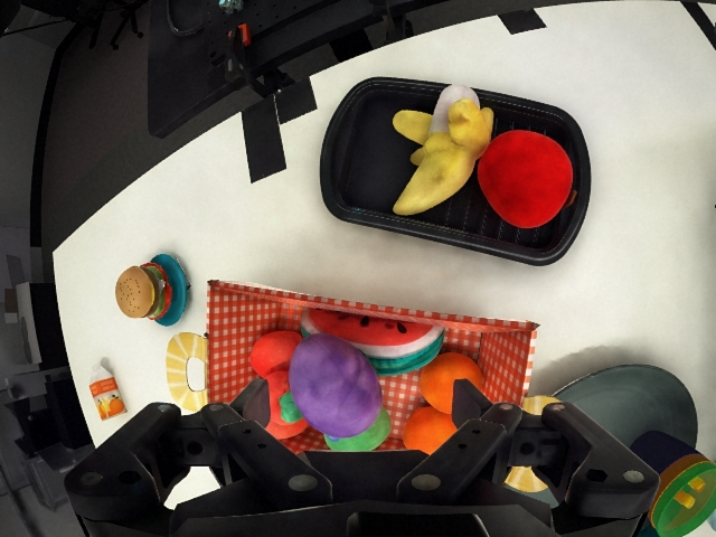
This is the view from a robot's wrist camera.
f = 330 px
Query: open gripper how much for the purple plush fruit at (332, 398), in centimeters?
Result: About 7.9cm.
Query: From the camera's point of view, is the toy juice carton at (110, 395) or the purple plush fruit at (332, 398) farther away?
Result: The toy juice carton.
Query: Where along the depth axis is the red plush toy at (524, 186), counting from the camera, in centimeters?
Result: About 21.2cm.
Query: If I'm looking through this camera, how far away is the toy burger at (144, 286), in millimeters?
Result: About 353mm.
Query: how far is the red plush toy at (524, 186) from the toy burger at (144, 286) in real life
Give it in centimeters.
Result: About 41.4cm.
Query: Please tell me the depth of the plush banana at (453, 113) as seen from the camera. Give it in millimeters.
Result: About 219mm.
